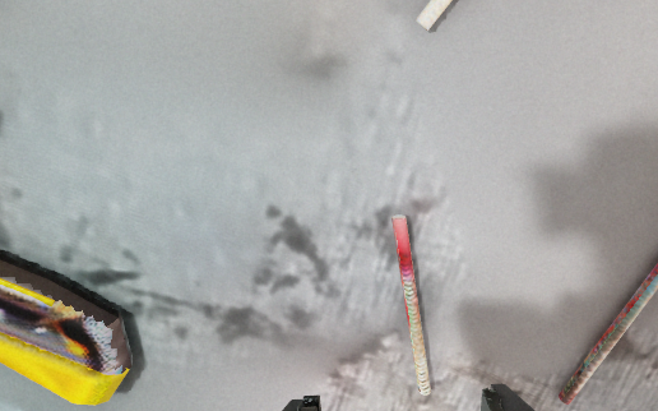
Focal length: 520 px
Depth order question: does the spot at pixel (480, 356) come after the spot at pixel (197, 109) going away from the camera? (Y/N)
Y

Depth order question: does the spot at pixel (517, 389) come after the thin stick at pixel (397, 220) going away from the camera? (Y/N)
Y

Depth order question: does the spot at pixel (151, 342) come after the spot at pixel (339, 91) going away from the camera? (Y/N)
Y

